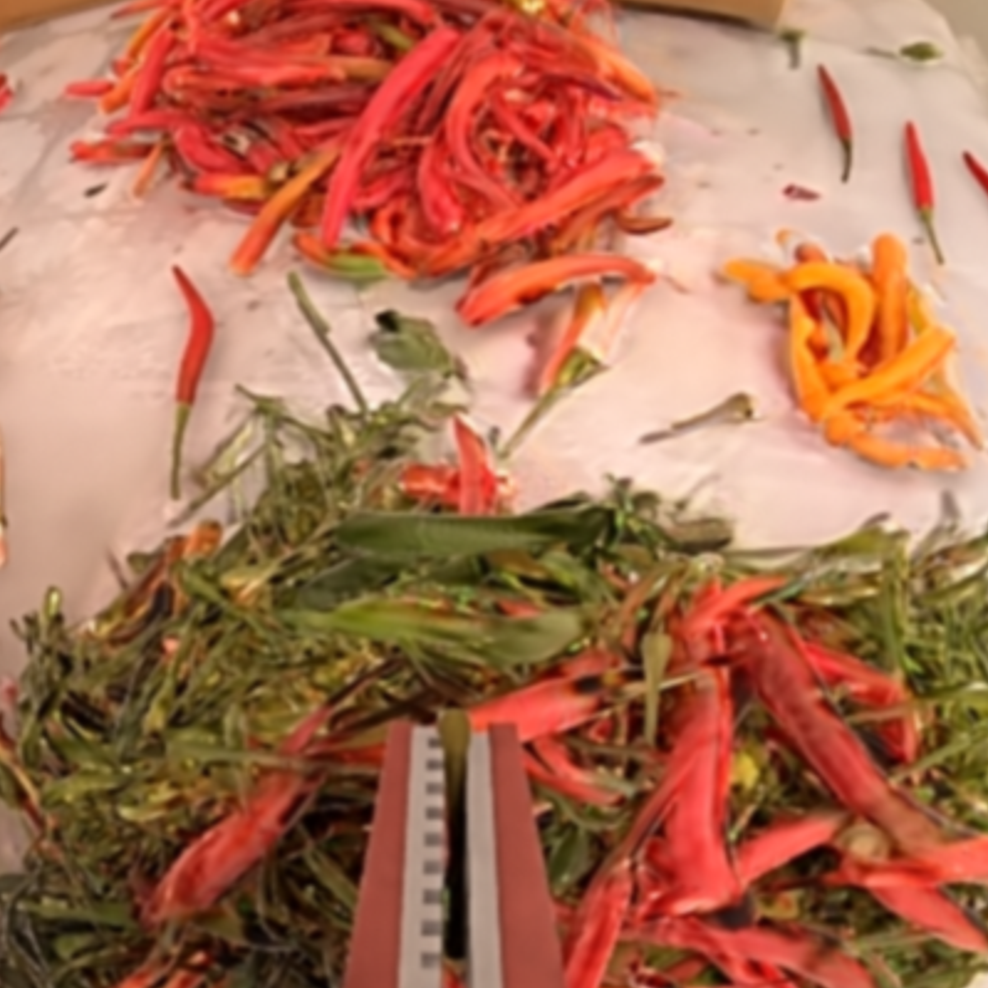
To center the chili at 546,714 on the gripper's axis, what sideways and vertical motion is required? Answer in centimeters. 1.8 centimeters right and 1.7 centimeters down
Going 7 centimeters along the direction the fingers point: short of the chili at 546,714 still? No
